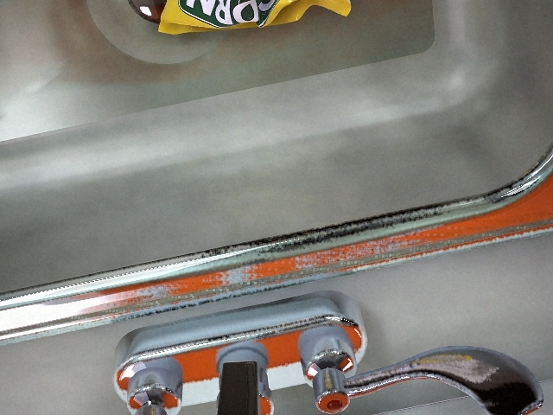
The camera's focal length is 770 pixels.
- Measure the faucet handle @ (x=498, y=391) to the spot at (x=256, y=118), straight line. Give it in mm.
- ~233 mm
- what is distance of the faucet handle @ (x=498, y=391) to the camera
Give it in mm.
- Close to 379 mm.
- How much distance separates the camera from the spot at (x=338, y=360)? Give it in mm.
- It's about 431 mm away.
